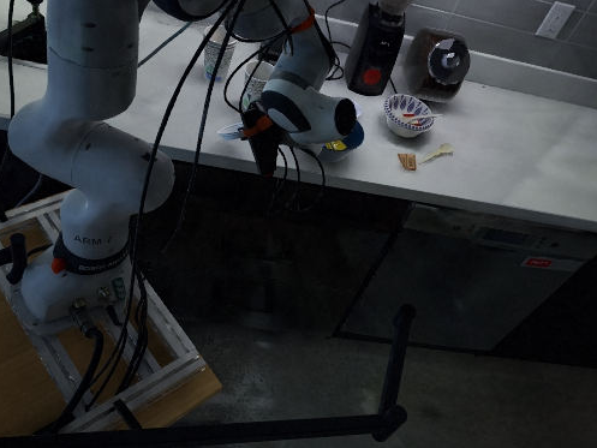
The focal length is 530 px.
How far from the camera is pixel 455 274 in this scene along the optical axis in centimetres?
164.6

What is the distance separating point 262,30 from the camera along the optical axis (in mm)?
769

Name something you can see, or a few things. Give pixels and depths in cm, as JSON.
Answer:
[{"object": "blue patterned bowl", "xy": [398, 102], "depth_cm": 154.5}, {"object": "dark kitchen cabinet", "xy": [252, 255], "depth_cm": 155.0}, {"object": "black coffee grinder", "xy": [378, 31], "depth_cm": 147.6}]

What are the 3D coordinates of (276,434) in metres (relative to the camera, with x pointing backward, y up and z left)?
(-0.656, -0.258, 0.027)

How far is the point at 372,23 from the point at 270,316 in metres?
1.01

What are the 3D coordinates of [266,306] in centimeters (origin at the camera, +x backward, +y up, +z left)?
(-178.8, -27.8, 10.9)

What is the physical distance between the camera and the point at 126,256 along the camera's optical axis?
3.221 feet

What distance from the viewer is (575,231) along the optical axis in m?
1.50

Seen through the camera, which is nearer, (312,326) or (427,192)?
(427,192)

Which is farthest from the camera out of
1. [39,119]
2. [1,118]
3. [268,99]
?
[1,118]

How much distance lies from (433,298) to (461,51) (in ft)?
2.56

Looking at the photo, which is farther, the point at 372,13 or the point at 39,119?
the point at 372,13

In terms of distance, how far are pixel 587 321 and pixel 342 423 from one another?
1.56 metres

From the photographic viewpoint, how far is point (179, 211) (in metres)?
1.45

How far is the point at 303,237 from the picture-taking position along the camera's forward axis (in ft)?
5.04

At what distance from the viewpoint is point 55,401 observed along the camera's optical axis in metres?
0.95

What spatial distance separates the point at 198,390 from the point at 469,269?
37.44 inches

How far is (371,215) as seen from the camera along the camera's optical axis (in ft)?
4.74
